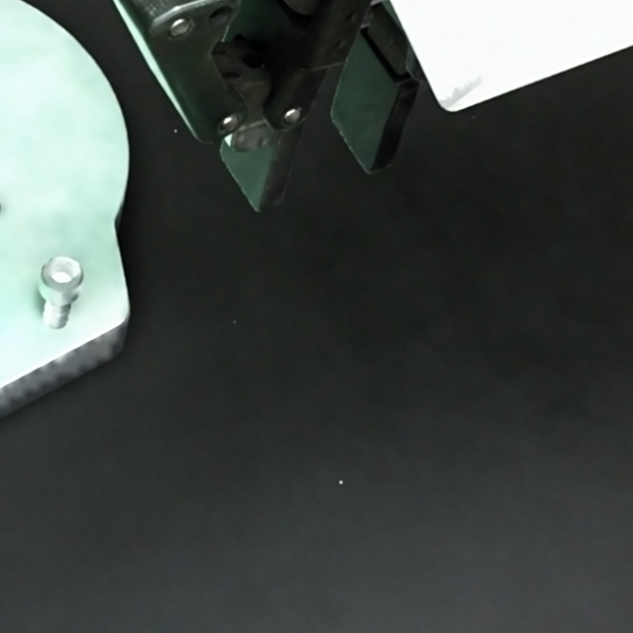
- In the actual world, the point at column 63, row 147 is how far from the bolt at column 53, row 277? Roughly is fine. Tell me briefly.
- Close to 7 centimeters.
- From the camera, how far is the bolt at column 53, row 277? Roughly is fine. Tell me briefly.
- Looks like 63 centimeters.
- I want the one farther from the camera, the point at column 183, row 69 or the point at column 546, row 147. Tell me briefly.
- Probably the point at column 546, row 147.
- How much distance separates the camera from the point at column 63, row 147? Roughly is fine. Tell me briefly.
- 68 centimeters or so.
